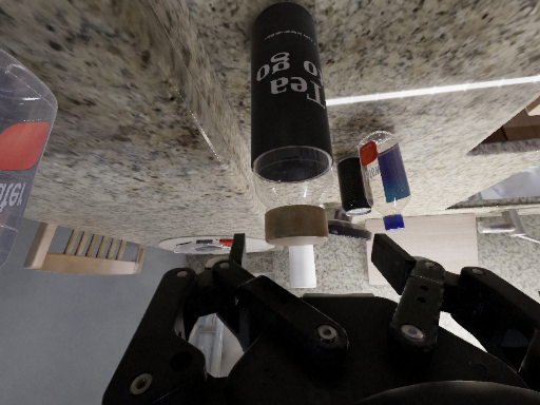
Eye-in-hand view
Q1. Quick one: depth of the chair at [37, 261]? A rough figure will do.
A1. 0.67 m

Q2. Before I go further, how long is the clear water bottle at [393, 184]? A rough figure will do.
A2. 0.15 m

Q3. Which is the far one, the round woven placemat at [213, 237] or the paper towel roll at [297, 258]?
A3. the paper towel roll

